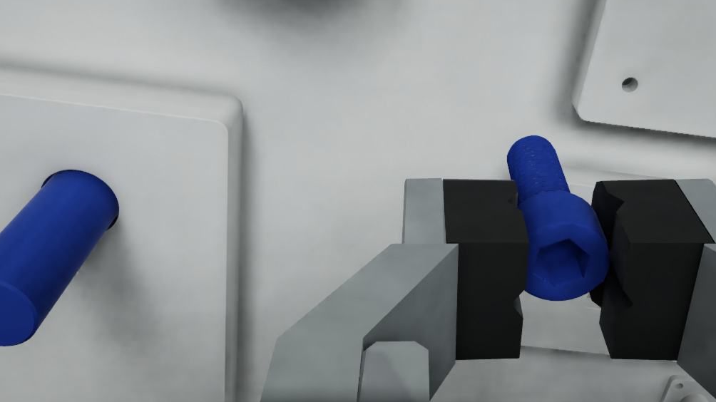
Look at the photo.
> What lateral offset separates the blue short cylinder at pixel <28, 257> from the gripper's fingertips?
3.5 inches to the left
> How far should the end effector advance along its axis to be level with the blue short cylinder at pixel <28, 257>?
0.7 inches
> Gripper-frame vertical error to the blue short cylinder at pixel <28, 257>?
0.8 inches down
